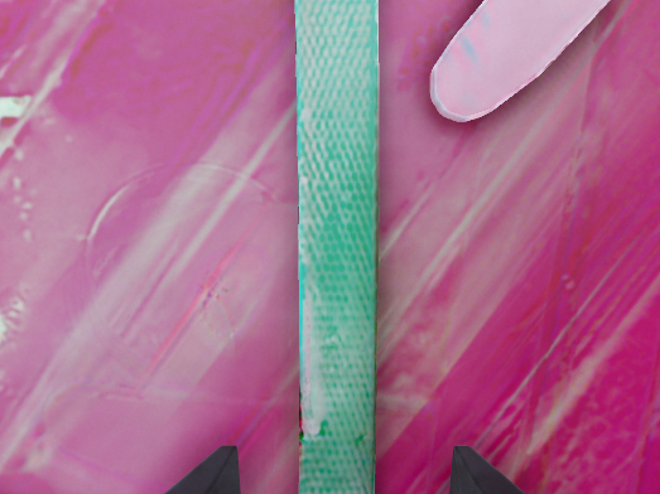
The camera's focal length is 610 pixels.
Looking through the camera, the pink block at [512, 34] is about 107 mm away.
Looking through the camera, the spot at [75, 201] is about 120 mm away.
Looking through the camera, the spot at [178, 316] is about 122 mm away.
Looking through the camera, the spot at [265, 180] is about 119 mm away.
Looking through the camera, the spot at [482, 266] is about 120 mm away.
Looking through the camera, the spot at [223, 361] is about 123 mm away.
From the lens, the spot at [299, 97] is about 115 mm away.
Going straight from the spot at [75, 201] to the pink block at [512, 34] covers 88 mm.
